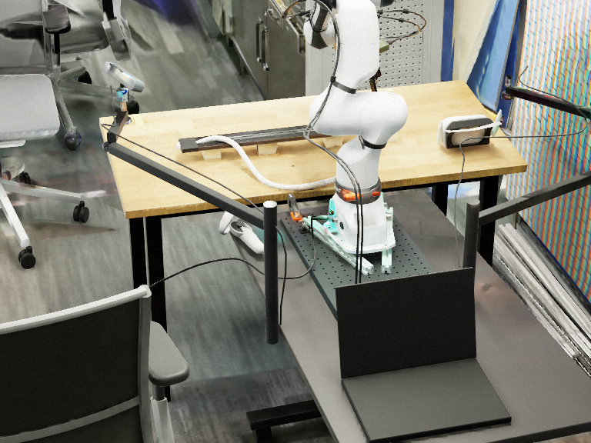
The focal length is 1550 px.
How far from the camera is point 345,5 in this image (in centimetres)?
392.1

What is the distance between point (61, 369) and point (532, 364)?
44.53 inches

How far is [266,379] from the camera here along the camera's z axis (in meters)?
4.905

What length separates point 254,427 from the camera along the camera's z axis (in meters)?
4.588

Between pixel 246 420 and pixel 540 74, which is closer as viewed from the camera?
pixel 246 420

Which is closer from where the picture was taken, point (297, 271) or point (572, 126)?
point (297, 271)

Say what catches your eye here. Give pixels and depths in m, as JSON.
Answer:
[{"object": "headset", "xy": [473, 128], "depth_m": 4.645}, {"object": "laptop", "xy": [418, 330], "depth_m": 3.677}, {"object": "white rope", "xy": [317, 184], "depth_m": 4.476}, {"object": "controller", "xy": [236, 229], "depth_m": 4.211}]

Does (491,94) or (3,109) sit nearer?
(3,109)

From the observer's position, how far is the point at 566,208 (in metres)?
5.109

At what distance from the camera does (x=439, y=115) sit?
4.880m

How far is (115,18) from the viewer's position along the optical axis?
5.942m

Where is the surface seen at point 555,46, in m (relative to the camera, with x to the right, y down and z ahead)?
(0.852, -0.573, 5.061)

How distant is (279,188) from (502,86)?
1.766 m

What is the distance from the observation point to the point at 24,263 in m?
5.445

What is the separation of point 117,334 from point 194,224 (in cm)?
226.6

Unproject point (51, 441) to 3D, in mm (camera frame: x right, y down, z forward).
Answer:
(-567, 513, 3602)

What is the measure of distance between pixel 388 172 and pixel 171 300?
3.599 feet

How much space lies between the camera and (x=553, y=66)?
5.094m
